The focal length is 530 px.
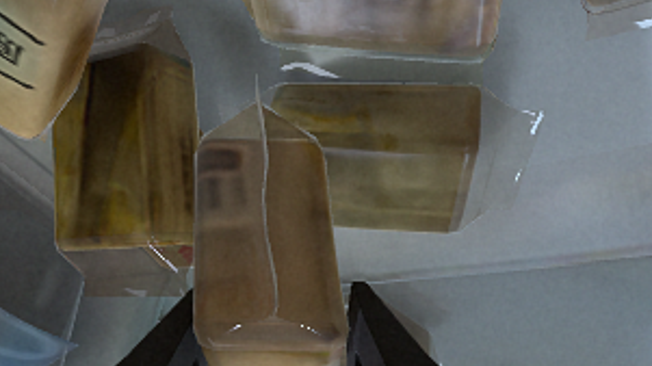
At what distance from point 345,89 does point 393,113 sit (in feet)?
0.07

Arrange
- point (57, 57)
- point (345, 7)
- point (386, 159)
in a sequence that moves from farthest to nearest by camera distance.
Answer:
1. point (386, 159)
2. point (57, 57)
3. point (345, 7)

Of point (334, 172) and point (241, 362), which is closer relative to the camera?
point (241, 362)

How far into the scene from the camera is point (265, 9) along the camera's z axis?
3.92 inches

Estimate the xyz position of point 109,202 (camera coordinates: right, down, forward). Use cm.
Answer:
(-6.8, 0.6, 16.2)

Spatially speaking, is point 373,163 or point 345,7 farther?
point 373,163

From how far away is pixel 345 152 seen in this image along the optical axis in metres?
0.17

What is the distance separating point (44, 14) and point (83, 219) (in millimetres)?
77

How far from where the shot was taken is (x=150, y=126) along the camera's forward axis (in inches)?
6.35

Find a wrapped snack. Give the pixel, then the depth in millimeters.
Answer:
(241, 213), 96 millimeters

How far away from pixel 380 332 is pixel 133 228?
0.326ft

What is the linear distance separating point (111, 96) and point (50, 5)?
0.06 m

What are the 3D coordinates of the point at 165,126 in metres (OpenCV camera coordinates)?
(-0.051, -0.018, 0.167)

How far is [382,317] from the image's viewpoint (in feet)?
0.30

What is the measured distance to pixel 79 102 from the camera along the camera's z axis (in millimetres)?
170

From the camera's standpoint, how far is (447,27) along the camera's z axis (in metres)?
0.10

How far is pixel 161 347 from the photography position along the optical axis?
0.08m

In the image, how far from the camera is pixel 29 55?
0.12 m
